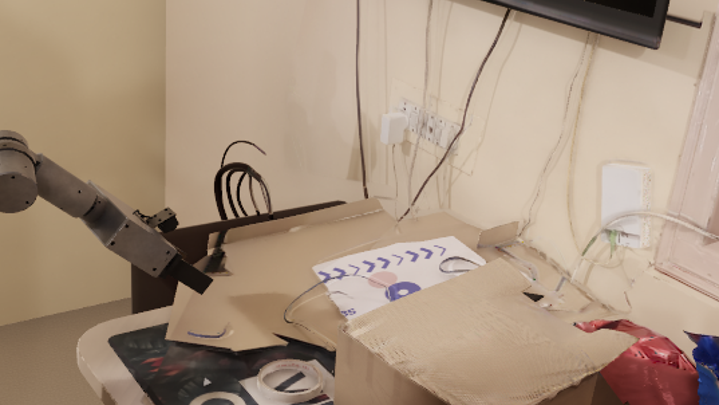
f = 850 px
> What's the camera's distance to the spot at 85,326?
approximately 2.63 m
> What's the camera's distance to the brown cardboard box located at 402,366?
approximately 0.97 m
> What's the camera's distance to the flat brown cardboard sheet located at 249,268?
approximately 1.40 m
